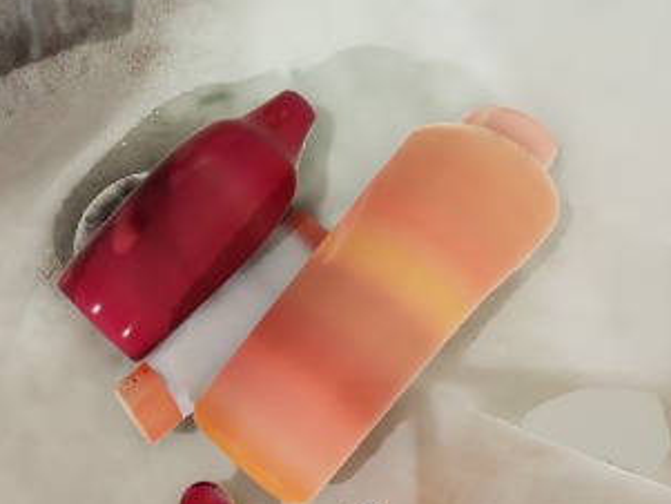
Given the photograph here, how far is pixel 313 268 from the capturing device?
0.904ft

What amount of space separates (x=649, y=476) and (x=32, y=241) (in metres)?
0.34

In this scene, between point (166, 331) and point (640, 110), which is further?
point (640, 110)

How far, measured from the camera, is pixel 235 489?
305 millimetres

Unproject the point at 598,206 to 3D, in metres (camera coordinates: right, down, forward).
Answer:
(0.115, -0.022, 0.341)

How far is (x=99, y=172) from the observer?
34.0 cm

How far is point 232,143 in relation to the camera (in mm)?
302

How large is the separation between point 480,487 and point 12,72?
0.28 meters

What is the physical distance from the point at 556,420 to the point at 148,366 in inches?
7.98

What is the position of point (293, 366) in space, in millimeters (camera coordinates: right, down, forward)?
(-25, 51, 248)

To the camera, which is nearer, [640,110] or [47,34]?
[47,34]

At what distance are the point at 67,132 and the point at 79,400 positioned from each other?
0.17 meters

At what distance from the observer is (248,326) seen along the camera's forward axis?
306mm

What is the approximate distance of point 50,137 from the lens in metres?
0.28

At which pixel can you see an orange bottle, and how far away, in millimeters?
(420, 248), 267 millimeters

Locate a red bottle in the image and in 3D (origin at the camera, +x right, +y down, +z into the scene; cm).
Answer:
(179, 197), at (-9.0, -3.0, 28.8)

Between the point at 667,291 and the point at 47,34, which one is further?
the point at 667,291

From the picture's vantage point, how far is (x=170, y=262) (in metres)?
0.28

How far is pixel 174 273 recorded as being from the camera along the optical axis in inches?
11.18
